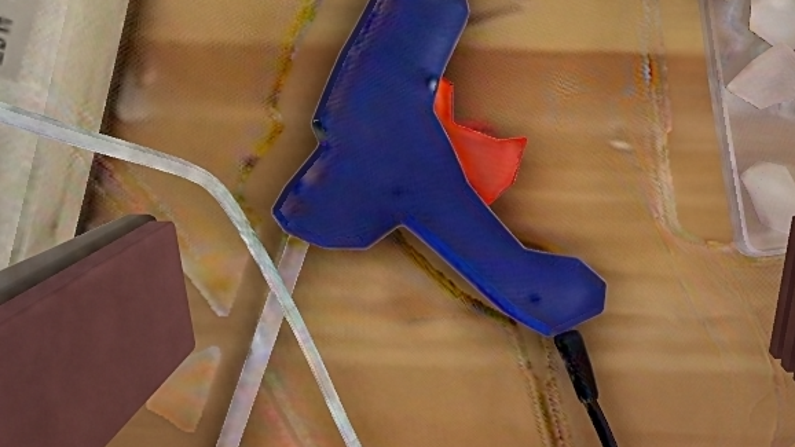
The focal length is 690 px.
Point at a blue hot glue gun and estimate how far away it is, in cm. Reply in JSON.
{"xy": [369, 179], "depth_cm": 21.6}
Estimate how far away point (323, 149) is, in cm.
21.7
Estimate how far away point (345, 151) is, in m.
0.215
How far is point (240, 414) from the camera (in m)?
0.231
